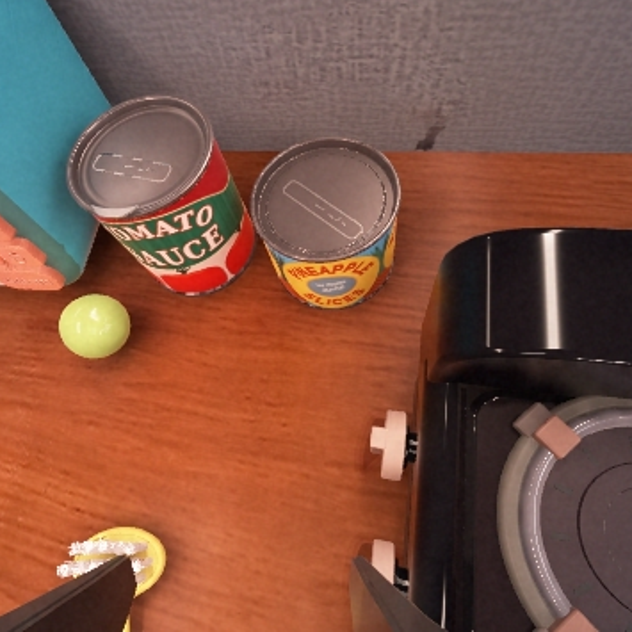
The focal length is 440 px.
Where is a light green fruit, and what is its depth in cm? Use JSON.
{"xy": [91, 332], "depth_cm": 21.8}
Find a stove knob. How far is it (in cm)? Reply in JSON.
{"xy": [392, 460], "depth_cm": 16.4}
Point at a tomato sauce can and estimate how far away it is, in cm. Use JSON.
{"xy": [193, 260], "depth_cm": 21.8}
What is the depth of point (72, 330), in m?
0.218
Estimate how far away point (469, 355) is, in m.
0.130
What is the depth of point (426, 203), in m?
0.250
